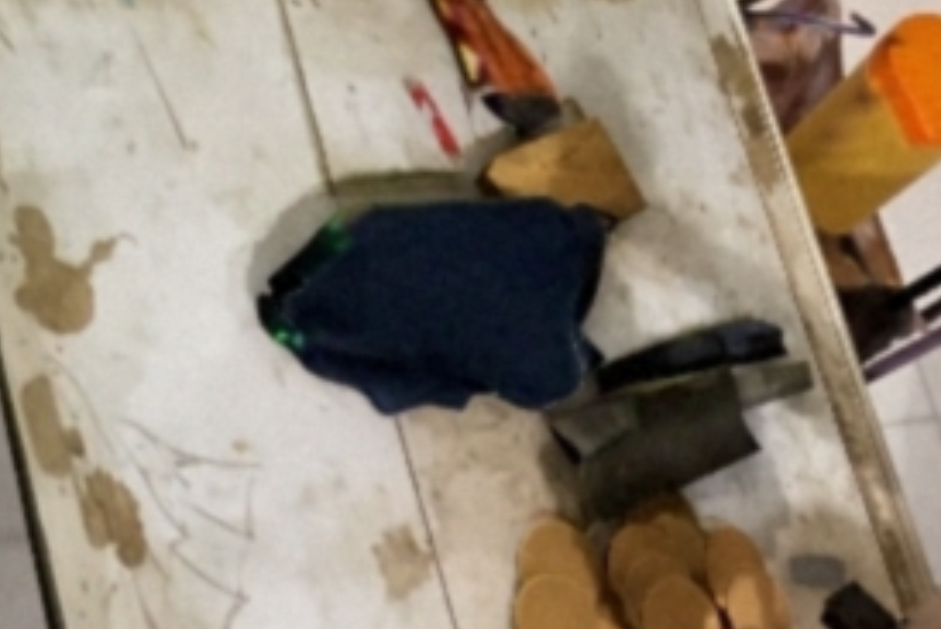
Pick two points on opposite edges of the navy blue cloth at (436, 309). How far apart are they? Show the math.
True size: about 12.4 cm
Edge pixels: (434, 202), (439, 408)
Size in the image = sqrt((439 - 434)^2 + (408 - 202)^2) = 206 px
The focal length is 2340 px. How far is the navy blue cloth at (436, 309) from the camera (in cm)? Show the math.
Depth = focal length * true size / size in the image = 2340 * 12.4 / 206 = 140.9 cm
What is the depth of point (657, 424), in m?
1.431
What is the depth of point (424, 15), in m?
1.502
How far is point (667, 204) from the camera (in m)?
1.529
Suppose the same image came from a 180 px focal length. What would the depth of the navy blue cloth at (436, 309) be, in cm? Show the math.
Depth = focal length * true size / size in the image = 180 * 12.4 / 206 = 10.8 cm
